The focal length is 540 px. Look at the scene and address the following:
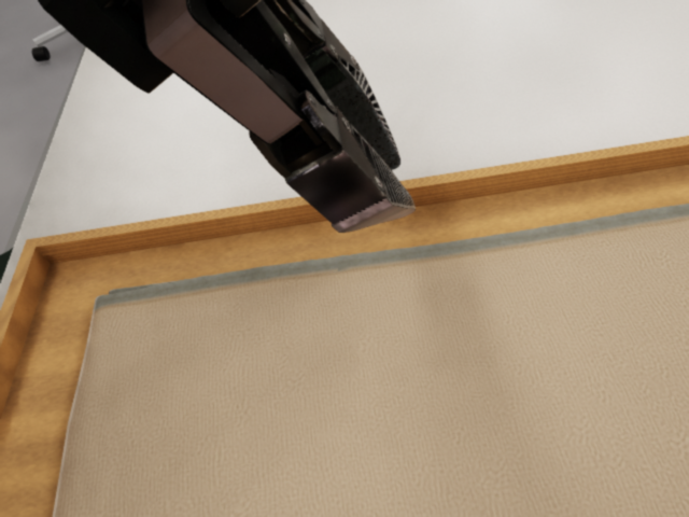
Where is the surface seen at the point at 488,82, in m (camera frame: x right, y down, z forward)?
(0.116, -0.142, 0.435)

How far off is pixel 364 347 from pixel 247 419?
66mm

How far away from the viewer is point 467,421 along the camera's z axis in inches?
9.55

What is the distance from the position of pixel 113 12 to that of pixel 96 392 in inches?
7.27

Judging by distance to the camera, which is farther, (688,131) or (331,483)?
(688,131)

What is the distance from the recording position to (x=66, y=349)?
1.004 feet

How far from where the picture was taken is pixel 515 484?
0.226m

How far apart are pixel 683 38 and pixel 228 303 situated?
0.425 m

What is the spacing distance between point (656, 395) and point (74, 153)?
43.4 centimetres

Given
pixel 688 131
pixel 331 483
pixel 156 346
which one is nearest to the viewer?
pixel 331 483

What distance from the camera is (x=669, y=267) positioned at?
282mm

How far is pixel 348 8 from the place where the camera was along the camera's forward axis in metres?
0.542

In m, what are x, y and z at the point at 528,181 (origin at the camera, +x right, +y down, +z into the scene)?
(0.115, -0.048, 0.339)

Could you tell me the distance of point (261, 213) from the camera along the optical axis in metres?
0.336

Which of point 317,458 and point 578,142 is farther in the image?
point 578,142

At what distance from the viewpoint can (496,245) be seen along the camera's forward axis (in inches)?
12.08

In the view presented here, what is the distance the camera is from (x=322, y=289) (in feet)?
0.974

